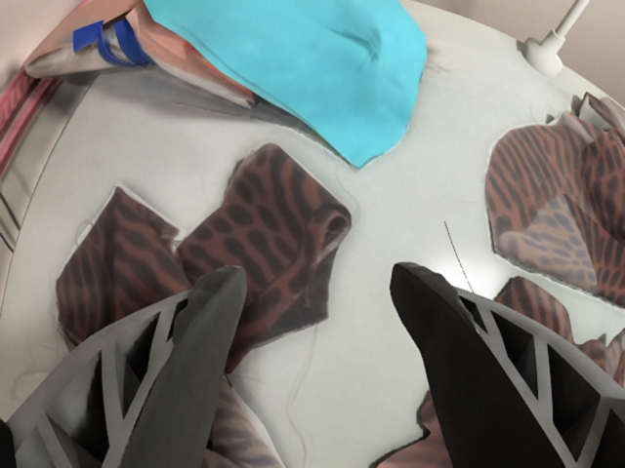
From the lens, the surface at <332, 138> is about 14.8 cm away.
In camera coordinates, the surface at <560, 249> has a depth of 13.0 cm.
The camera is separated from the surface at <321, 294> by 12.8 cm.
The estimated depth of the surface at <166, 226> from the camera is 13.8 cm.
